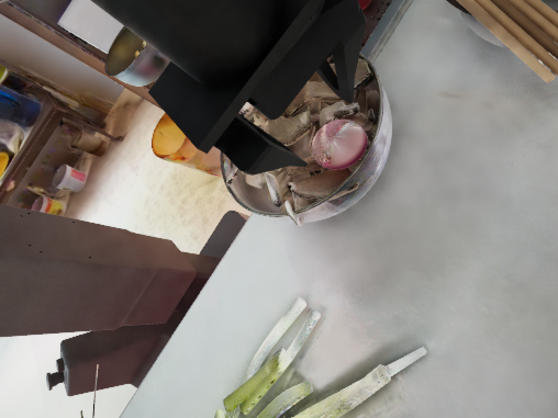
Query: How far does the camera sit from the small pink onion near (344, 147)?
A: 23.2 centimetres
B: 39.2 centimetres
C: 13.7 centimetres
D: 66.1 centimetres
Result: A
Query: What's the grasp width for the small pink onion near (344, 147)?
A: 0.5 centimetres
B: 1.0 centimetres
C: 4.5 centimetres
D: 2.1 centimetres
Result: C
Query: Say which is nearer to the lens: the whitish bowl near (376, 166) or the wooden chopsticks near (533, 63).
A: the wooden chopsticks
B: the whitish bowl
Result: A
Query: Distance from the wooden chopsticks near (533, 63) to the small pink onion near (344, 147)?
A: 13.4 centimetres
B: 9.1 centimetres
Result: A
